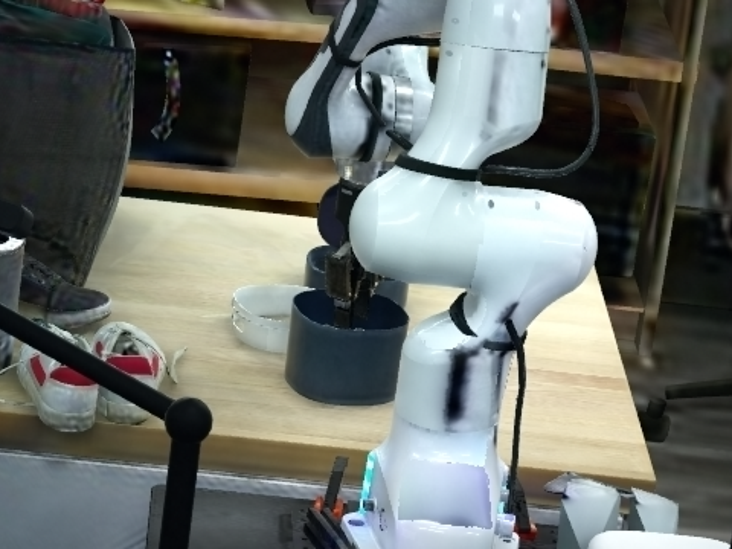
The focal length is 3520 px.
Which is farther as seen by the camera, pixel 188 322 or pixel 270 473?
pixel 188 322

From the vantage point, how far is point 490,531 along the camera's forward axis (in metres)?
3.555

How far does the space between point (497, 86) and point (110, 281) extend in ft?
3.334

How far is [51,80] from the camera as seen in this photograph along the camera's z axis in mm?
4252

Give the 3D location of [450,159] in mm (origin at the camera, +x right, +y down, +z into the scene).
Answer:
(84, -115, 3502)

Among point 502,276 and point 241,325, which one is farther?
point 241,325

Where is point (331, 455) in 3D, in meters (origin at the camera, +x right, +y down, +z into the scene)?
(-0.039, 0.204, 3.966)

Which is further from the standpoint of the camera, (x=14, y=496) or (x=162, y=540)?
(x=14, y=496)

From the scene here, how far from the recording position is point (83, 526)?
3.979 meters

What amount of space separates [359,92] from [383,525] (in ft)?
1.759

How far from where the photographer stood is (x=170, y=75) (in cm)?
438.9

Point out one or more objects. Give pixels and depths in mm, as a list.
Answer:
- white red shoe (55, 388): 3890 mm

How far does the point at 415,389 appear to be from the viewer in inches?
140.72

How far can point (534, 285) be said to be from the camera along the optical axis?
3.532 m

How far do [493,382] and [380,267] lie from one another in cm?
17.1

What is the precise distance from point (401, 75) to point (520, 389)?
1.640ft

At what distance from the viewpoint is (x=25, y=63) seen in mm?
4246

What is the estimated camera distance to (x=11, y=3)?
4373mm
